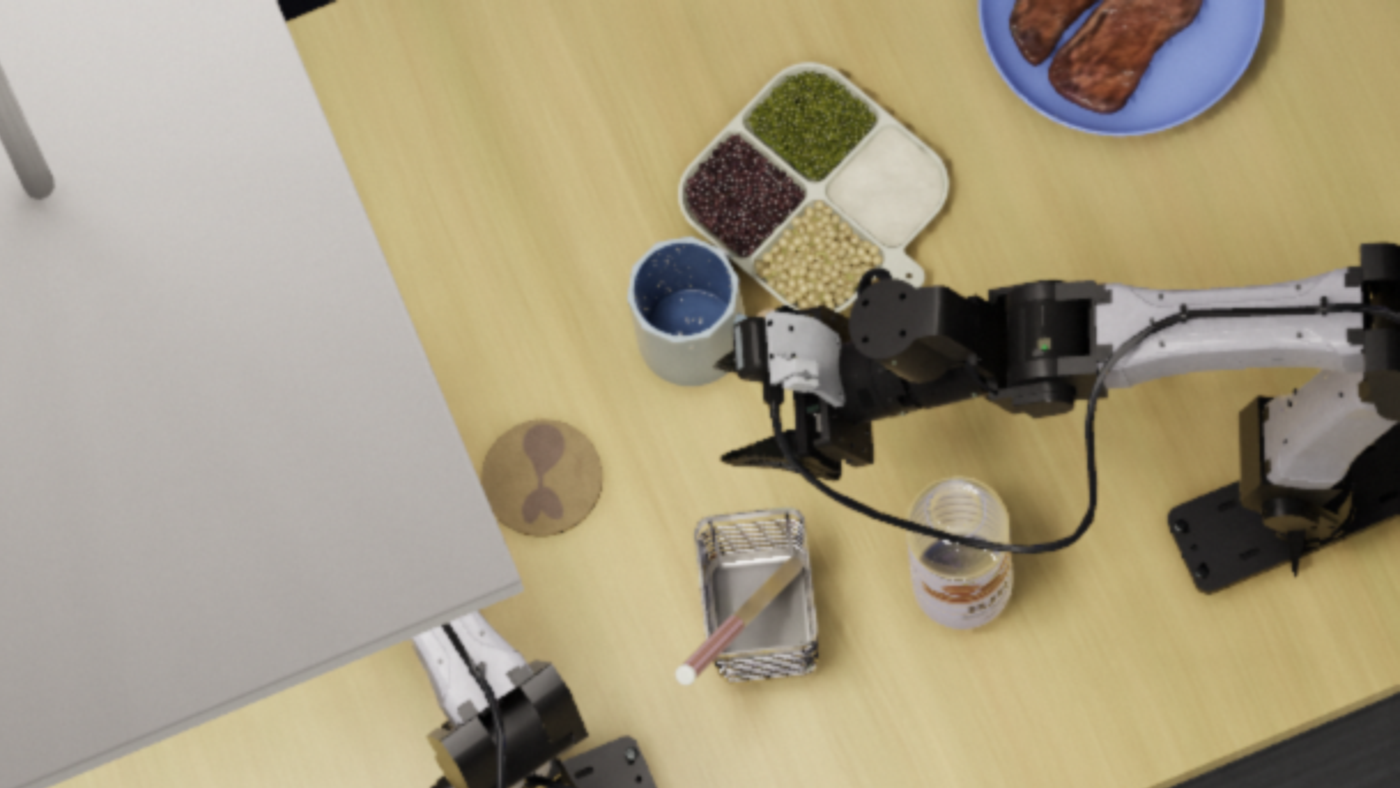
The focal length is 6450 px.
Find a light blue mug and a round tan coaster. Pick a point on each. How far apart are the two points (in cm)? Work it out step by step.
Light blue mug: at (704, 288), depth ≈ 481.3 cm
Round tan coaster: at (516, 481), depth ≈ 478.9 cm
Gap in the image plane ≈ 20.1 cm
Depth gap = 481.3 - 478.9 = 2.4 cm
Total distance = √(gap in the image plane² + depth gap²) = √(20.1² + 2.4²) = 20.2 cm
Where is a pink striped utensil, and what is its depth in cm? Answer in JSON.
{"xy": [732, 623], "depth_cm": 464.0}
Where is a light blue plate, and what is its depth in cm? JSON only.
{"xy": [1203, 63], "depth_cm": 483.6}
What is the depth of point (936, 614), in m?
4.700
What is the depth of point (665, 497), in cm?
477.9
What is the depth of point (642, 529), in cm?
477.4
